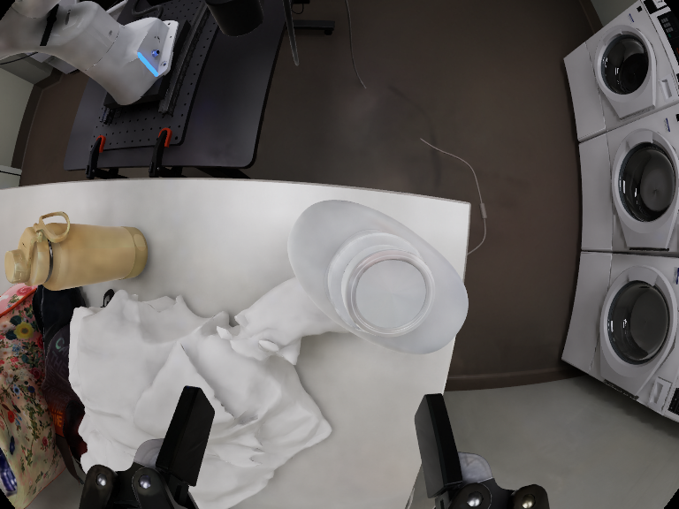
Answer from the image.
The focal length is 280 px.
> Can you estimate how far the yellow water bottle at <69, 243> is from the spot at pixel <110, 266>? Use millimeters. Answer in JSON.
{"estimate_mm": 92}
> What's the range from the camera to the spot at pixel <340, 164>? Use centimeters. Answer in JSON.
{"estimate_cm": 133.6}
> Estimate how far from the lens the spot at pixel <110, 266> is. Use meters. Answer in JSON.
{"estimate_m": 0.330}
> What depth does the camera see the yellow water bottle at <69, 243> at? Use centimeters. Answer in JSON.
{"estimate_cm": 24.4}
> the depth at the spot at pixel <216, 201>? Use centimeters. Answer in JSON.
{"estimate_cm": 42.5}
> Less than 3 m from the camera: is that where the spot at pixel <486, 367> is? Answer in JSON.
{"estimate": true}
